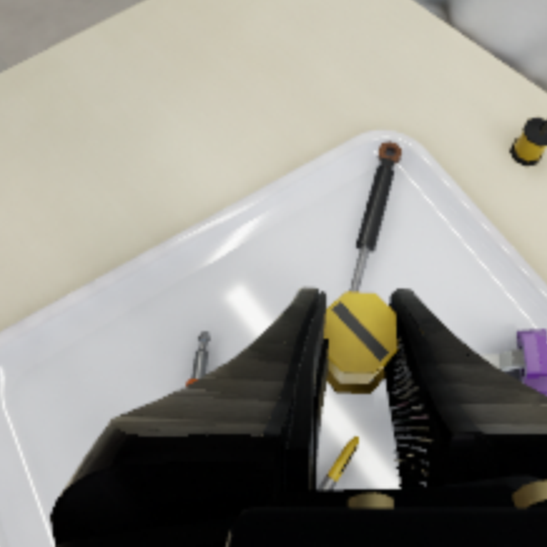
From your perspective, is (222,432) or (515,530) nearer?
(515,530)

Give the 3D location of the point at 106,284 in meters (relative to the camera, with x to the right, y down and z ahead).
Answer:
(-0.074, -0.001, 0.249)

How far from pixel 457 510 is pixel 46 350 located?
0.249 m

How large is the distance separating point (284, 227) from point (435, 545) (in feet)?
0.760

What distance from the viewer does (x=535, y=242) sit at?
233 millimetres

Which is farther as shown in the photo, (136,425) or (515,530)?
(136,425)

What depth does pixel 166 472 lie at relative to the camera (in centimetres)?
5.5

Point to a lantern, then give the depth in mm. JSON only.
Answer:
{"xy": [535, 144], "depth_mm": 225}

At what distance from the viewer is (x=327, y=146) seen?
0.887 ft

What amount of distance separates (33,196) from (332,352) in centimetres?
23.6

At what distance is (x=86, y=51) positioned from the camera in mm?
316

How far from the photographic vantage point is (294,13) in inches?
12.13

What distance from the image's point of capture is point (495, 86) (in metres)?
0.267

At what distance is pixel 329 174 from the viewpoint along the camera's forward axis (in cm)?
25.6

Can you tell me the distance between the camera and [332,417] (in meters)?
0.222

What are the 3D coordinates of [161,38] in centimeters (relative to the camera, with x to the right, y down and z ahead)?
(-7.2, -16.9, 31.3)

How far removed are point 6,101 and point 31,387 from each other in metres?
0.180
